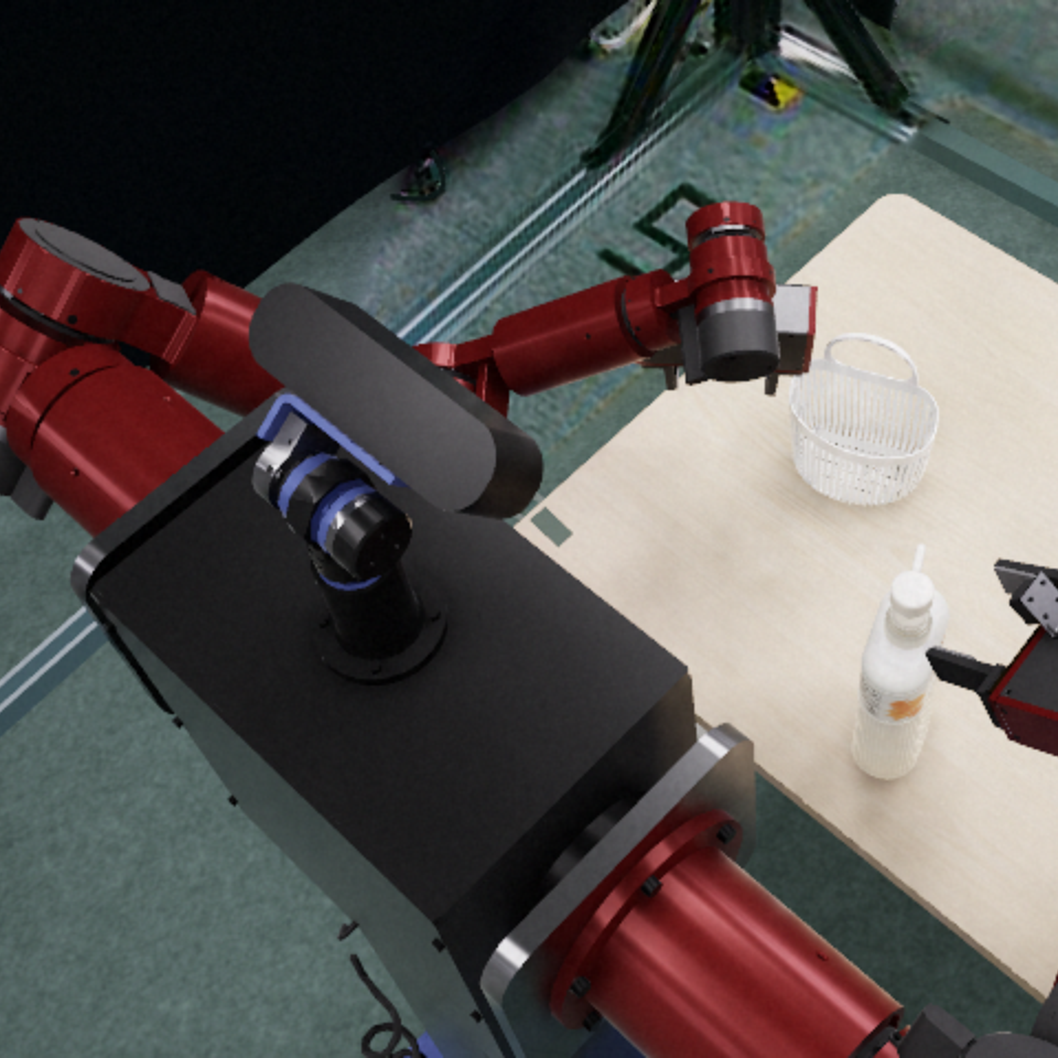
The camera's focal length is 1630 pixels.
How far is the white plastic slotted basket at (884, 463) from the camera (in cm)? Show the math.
Actual size ≈ 16.1 cm
Edges: (864, 333), (864, 504)
Size in pixels = 504 − 333 = 171 px
Distance from the camera = focal length × actual size / size in pixels = 1630 × 16.1 / 171 = 153.5 cm
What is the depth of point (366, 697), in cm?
84.3
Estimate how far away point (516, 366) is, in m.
1.24
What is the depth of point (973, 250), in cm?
168.7
